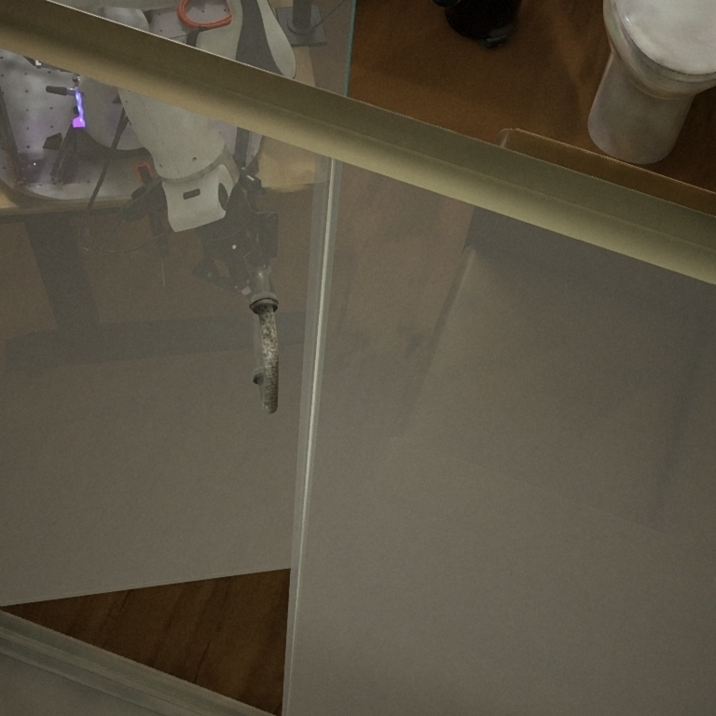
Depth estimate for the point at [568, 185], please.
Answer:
0.55 m.
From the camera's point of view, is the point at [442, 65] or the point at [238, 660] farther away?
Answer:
The point at [442, 65].
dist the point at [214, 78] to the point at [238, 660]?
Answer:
1.98 m.
